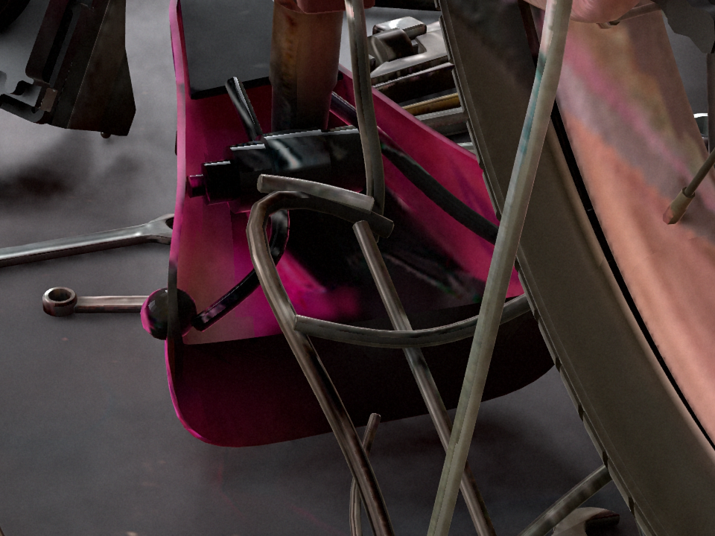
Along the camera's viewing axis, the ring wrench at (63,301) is 778 millimetres out.
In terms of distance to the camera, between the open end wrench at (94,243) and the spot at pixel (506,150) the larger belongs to the open end wrench at (94,243).
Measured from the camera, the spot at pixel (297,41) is 692 millimetres away.
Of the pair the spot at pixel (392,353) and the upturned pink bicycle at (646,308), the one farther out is the spot at pixel (392,353).
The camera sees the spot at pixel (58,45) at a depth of 808 millimetres.
